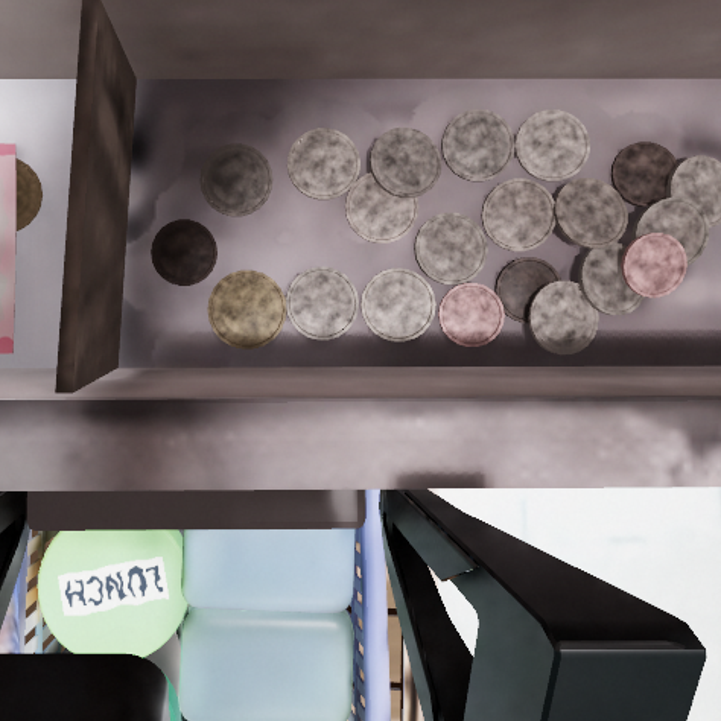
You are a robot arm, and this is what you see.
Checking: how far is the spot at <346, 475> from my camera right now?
130mm
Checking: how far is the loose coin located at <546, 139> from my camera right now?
190mm
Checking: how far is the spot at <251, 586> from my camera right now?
373mm
